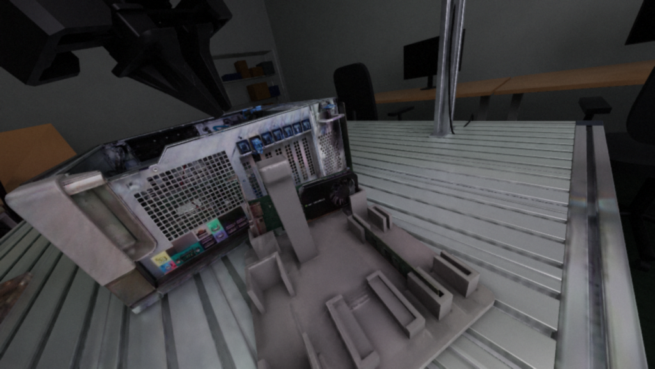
depth from camera for the green ram stick at (x=376, y=244) It's 24 cm away.
Depth to the spot at pixel (x=242, y=233), please. Roughly 31 cm.
Check: the spot at pixel (x=425, y=137) nearer than 20 cm to camera? Nope
Distance from camera: which is greater, the spot at pixel (x=334, y=193) or the spot at pixel (x=624, y=231)? The spot at pixel (x=624, y=231), by depth.
the depth at the spot at pixel (x=438, y=319)? Somewhere near 17 cm.
How far off is the spot at pixel (x=41, y=41) from whoever took this picture? Maybe 10 cm.
What's the range from the camera to the spot at pixel (x=185, y=124)? It's about 56 cm away.
